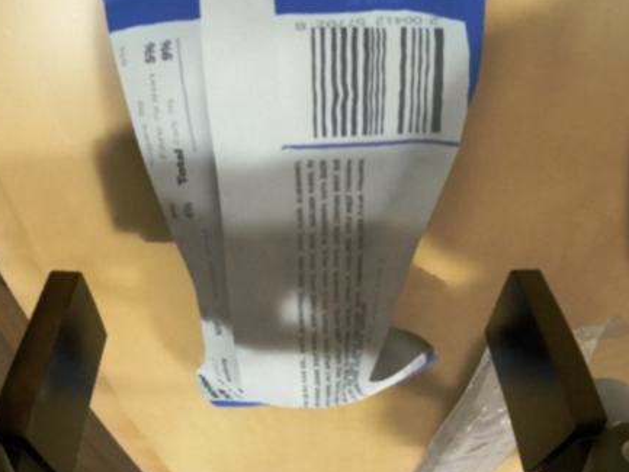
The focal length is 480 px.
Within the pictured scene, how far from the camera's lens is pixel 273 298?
0.310ft

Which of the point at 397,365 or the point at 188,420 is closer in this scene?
the point at 397,365

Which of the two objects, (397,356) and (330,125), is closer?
(330,125)

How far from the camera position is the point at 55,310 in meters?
0.077

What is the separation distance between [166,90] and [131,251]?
5.6 centimetres

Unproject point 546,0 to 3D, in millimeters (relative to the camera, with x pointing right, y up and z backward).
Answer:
(49, 48, -82)

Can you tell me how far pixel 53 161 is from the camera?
10.0 cm

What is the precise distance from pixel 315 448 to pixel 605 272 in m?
0.144

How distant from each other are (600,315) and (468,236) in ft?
0.258

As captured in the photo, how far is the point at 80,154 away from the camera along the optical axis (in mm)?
100

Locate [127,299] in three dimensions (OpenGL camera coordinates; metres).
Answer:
(-0.055, -0.019, -0.132)

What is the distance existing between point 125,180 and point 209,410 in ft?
0.357

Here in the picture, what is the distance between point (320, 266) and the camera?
93 millimetres

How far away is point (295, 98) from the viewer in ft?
0.258

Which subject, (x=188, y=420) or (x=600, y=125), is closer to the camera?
(x=600, y=125)

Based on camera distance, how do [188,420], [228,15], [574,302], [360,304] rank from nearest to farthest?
[228,15] → [360,304] → [574,302] → [188,420]

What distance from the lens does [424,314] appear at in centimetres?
14.3

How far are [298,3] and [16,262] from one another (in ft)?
0.354

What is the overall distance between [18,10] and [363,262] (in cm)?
8.8

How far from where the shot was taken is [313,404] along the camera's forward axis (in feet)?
0.360

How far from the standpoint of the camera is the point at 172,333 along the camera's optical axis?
143 millimetres

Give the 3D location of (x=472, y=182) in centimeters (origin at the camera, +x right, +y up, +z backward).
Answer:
(3.9, 1.3, -11.2)

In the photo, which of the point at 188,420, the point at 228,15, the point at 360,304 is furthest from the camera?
the point at 188,420
